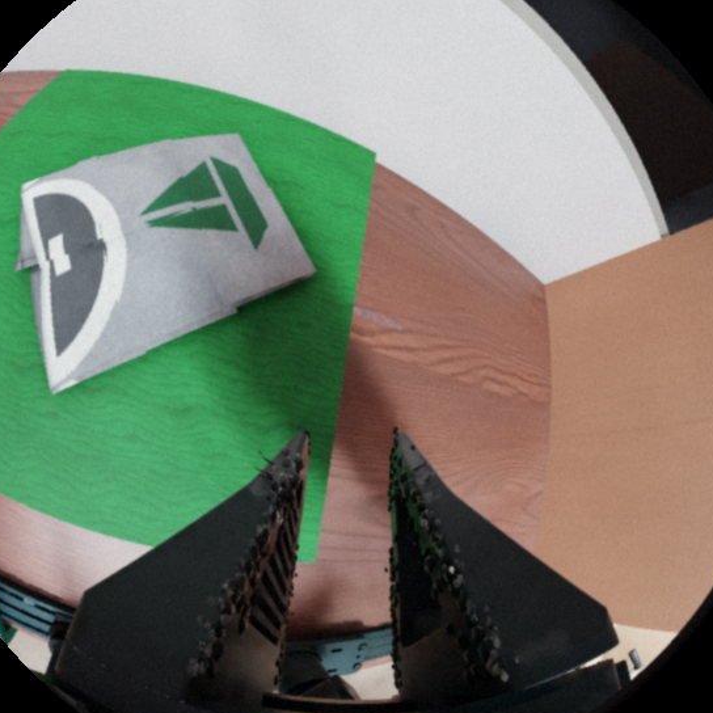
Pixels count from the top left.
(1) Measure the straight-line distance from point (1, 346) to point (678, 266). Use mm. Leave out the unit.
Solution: 982
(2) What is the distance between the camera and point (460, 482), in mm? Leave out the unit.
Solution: 428
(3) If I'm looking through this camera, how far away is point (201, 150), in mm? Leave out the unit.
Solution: 192
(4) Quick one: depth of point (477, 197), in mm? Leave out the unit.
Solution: 507
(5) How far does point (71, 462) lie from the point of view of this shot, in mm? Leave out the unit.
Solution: 130
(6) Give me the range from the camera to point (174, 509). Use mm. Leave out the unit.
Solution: 161
